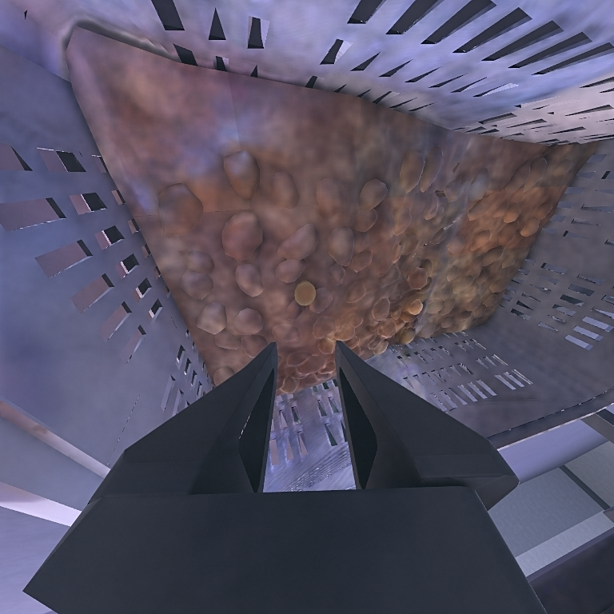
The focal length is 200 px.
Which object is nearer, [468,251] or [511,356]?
[468,251]

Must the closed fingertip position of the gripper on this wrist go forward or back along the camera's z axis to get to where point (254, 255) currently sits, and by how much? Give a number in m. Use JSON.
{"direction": "forward", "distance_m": 0.048}

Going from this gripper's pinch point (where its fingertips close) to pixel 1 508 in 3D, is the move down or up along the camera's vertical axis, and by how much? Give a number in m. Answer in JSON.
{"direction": "down", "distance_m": 0.484}

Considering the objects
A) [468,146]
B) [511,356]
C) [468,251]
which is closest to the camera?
[468,146]

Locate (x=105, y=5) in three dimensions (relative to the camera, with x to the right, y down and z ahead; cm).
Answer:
(-8.3, -12.3, 8.0)

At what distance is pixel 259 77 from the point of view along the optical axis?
4.68 inches

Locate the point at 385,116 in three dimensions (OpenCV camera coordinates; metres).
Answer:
(0.059, -0.142, 0.146)

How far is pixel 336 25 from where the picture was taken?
77 mm

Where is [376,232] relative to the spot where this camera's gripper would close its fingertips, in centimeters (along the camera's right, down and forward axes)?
(7.1, -10.2, 8.6)

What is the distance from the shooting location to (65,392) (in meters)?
0.072

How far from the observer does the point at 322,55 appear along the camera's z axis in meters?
0.095

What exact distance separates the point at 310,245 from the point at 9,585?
172.1 cm

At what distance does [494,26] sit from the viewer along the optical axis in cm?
7.5

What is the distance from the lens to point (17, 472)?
59 mm

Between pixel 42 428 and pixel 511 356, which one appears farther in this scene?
pixel 511 356

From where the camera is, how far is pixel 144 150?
0.117 metres

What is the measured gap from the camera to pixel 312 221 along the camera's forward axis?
16.3cm

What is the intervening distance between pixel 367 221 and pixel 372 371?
152 millimetres

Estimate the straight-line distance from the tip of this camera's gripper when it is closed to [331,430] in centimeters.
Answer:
18.6

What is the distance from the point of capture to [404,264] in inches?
9.97

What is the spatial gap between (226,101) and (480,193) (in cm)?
27.4

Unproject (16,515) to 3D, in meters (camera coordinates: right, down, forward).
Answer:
(-0.782, 0.561, 0.528)

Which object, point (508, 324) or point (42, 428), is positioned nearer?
point (42, 428)

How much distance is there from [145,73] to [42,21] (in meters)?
0.034

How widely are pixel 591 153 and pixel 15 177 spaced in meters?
0.506

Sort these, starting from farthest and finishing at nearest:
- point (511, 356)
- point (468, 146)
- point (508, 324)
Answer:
point (508, 324), point (511, 356), point (468, 146)

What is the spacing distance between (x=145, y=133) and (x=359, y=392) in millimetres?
177
